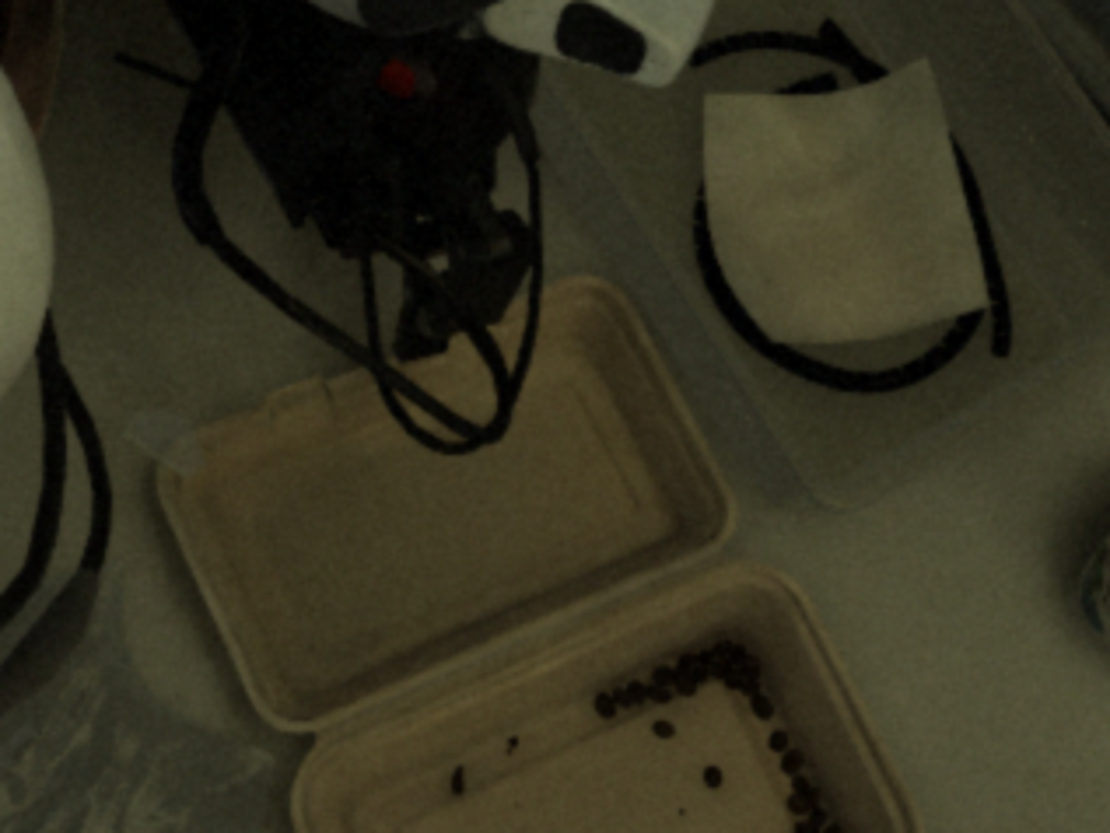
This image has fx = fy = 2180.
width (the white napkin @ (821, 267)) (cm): 12.1
